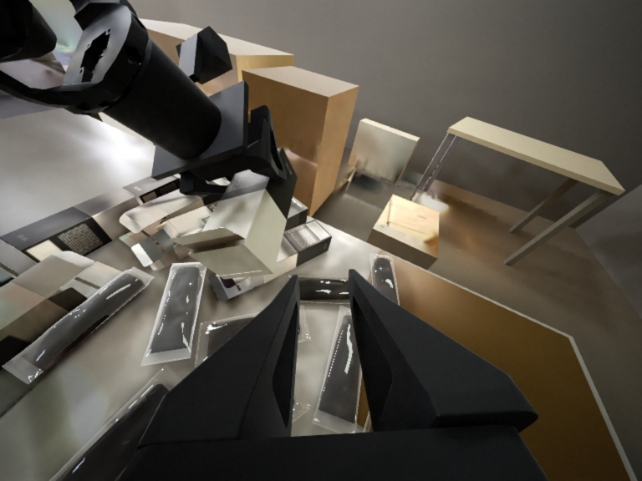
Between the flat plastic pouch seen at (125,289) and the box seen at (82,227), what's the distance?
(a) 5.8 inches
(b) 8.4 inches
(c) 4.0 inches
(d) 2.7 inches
(a)
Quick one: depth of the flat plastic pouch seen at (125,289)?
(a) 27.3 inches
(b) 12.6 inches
(b)
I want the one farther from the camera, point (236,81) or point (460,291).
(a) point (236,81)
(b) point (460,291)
(a)
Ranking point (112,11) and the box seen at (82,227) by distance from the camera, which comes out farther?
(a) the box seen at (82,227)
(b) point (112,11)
(a)
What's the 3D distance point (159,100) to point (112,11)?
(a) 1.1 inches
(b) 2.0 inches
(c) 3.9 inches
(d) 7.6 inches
(b)
